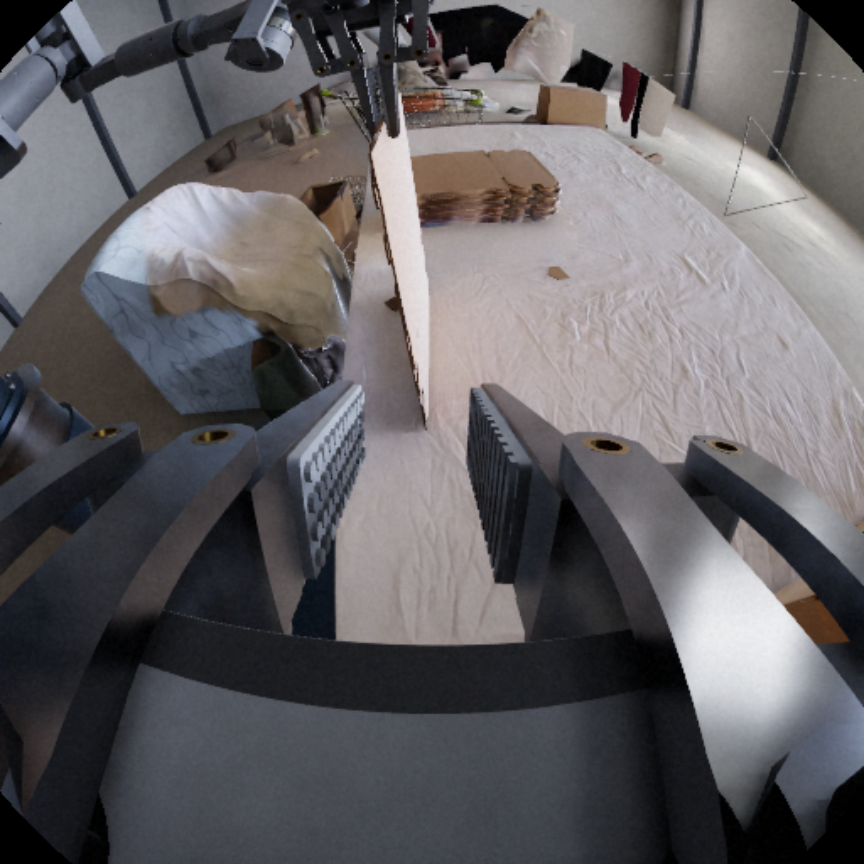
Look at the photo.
(1) How far must the end effector move forward until its tips are level with the partly folded cardboard box near (417, 370)? Report lengths in m. Just the number.
Solution: 0.243
(2) I need to center on the surface at (392, 10). Shift left or right?
Solution: left
(3) How far away does the surface at (383, 53) sit from the point where this was shot? Report lengths in m. Just the number.
Solution: 0.156
(4) how much further does the gripper need to advance to be level with the surface at (427, 2)
Report lengths in m. Just the number.
Solution: 0.099
(5) Depth to the surface at (392, 10), please. Report lengths in m. Just the number.
Solution: 0.130
(6) Which direction and how far sideways to align the fingertips with the surface at (383, 53)? Report lengths in m.
Solution: left by 0.024
(7) What's the planar correction from the current tool axis to the surface at (427, 2)? Report lengths in m.
Solution: right by 0.003, then up by 0.232
